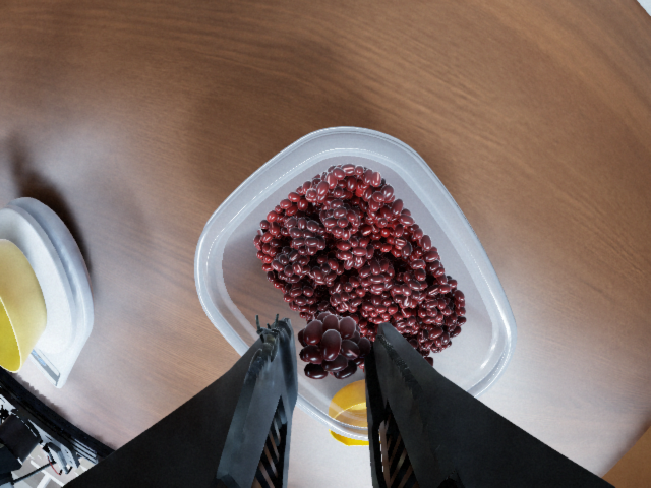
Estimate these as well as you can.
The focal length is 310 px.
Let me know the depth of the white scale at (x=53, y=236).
In camera coordinates, the white scale at (x=53, y=236) has a depth of 17.8cm.
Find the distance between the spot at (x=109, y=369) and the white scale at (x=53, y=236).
The vector from the spot at (x=109, y=369) to the white scale at (x=53, y=236) has a length of 15.1cm.
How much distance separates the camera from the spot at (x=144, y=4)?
The photo places the spot at (x=144, y=4) at a depth of 15.0cm.
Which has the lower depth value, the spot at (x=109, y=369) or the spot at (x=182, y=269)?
When the spot at (x=109, y=369) and the spot at (x=182, y=269) are compared by distance to the camera, the closer is the spot at (x=182, y=269).
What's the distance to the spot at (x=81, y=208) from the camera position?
The camera sees the spot at (x=81, y=208) at a depth of 19.7cm.
